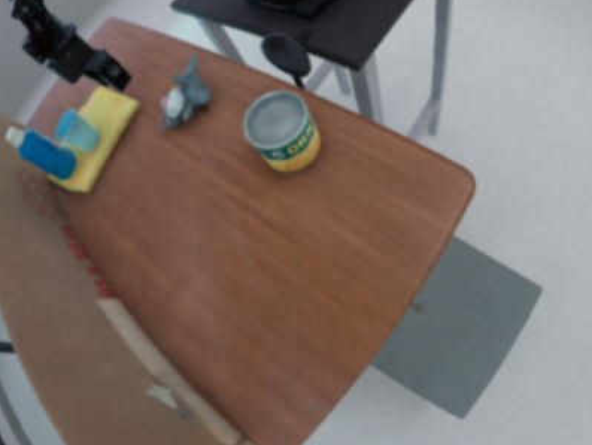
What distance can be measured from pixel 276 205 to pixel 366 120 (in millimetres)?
132

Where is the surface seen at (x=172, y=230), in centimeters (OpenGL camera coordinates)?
(-14.5, -1.2, -38.5)

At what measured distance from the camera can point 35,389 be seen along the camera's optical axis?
0.610 ft

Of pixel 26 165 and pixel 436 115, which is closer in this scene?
pixel 26 165

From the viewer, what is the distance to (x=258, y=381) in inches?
12.28

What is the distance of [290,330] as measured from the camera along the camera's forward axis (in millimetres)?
317

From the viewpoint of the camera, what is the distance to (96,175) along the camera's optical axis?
1.459 feet

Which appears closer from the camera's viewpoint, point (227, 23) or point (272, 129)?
point (272, 129)

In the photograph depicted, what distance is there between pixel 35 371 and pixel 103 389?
2.46 inches

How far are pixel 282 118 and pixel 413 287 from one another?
202 mm

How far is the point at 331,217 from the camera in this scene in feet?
1.09

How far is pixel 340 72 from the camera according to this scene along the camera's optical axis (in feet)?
3.56

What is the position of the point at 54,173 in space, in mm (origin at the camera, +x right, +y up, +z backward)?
(-374, 60, -433)

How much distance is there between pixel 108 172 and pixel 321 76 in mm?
774

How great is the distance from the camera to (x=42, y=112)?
0.57 meters

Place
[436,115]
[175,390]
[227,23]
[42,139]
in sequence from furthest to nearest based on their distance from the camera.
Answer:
[436,115]
[227,23]
[42,139]
[175,390]

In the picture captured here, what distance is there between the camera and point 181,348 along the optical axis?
0.34 metres

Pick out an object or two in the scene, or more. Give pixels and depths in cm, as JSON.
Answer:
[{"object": "cardboard box", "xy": [73, 345], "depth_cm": 26.0}, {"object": "blue detergent bottle", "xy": [61, 167], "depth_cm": 43.6}, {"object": "light blue cup", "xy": [72, 133], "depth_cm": 40.8}, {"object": "grey plush toy", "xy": [193, 94], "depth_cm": 40.2}, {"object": "yellow cloth", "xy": [118, 108], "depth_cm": 46.7}]
